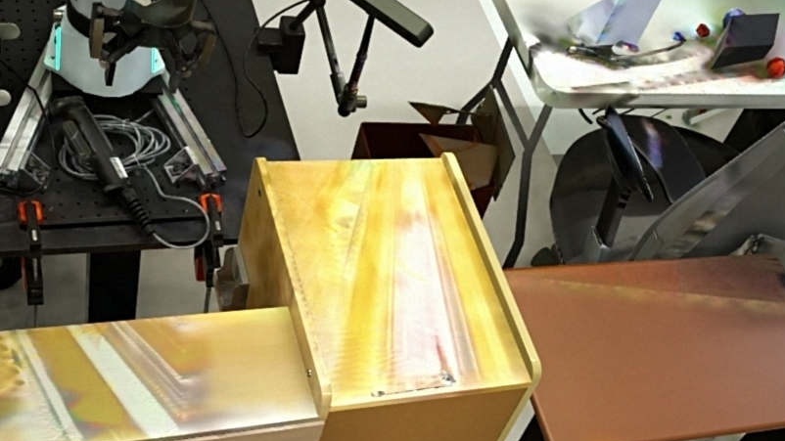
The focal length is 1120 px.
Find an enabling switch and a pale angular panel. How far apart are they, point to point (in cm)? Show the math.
Enabling switch: at (75, 126), depth ≈ 172.4 cm
Pale angular panel: at (640, 7), depth ≈ 226.6 cm
Offset across the image ≈ 98.8 cm
Depth offset = 226.6 - 172.4 = 54.2 cm
Distance = sqrt(offset across the image^2 + depth offset^2) = sqrt(98.8^2 + 54.2^2) = 112.7 cm
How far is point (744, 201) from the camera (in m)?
2.001
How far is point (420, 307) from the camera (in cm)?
140.8
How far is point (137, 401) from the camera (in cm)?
123.1
